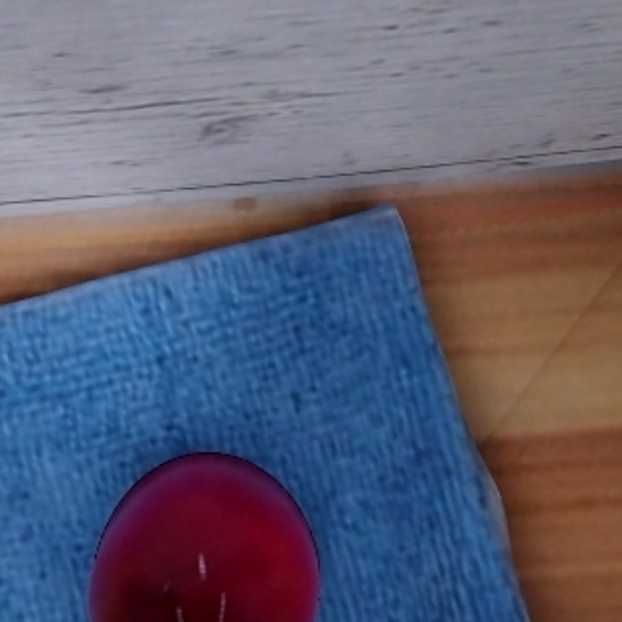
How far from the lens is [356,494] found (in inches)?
8.20

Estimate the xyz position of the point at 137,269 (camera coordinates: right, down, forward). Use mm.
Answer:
(-33, -8, 211)

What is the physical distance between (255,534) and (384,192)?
81 mm

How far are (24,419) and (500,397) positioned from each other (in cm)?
9.0

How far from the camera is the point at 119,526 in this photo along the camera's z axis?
18.2cm

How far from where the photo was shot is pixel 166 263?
0.212 meters

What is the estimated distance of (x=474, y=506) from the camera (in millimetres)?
210

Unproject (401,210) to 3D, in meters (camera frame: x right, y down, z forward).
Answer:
(0.018, -0.020, 0.225)

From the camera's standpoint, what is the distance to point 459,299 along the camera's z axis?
223 millimetres

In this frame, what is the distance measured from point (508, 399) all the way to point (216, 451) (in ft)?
0.187

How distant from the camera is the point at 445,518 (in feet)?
0.685

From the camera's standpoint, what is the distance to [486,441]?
220mm

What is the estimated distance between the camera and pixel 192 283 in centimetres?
21.1

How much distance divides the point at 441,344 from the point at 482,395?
0.012 meters
